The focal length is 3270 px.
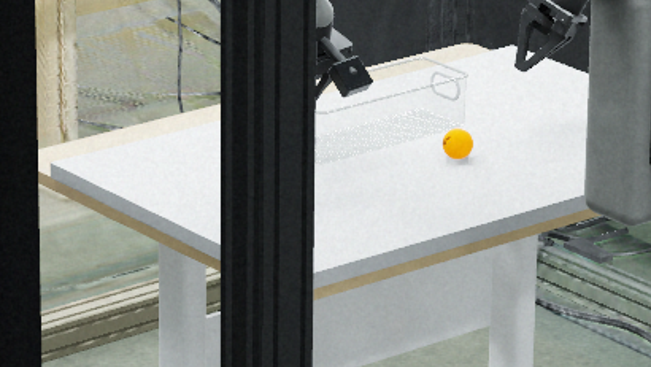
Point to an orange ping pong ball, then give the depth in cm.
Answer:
[461,140], 420.8 cm

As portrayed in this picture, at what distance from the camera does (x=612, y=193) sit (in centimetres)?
379.3

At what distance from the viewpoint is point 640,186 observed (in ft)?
12.379

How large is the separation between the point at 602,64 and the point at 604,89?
1.18 inches

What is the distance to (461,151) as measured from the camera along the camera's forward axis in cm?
421.1

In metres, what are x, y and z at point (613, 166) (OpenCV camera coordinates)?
(0.333, -0.020, 3.780)

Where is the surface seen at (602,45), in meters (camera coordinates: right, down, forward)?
(0.318, -0.158, 3.750)

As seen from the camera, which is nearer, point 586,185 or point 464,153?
point 586,185

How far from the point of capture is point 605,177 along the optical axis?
379.6 cm

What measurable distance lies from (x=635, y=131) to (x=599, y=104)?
58 millimetres

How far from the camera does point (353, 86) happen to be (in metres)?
4.083

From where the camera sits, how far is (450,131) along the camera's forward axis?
13.848 ft

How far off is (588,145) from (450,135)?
1.412 feet

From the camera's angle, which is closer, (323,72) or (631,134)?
(631,134)

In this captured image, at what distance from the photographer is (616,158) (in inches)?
148.55

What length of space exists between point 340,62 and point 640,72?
0.504 m

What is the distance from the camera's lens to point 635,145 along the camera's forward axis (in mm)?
3754

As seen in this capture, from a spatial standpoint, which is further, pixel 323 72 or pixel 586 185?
pixel 323 72
